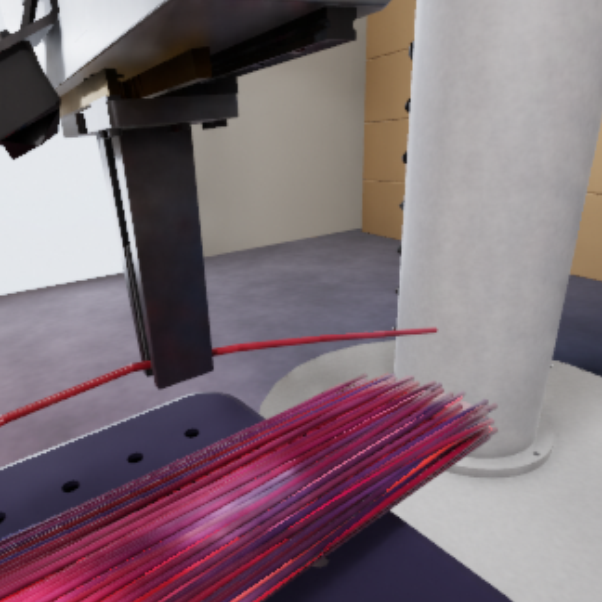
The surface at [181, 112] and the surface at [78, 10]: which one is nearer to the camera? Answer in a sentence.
Between the surface at [181, 112] and the surface at [78, 10], the one more in the foreground is the surface at [78, 10].
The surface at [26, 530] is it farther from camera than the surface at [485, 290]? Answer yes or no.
no
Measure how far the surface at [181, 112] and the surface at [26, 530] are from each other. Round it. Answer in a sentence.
Measured point to point, the surface at [181, 112] and the surface at [26, 530] are 7 inches apart.
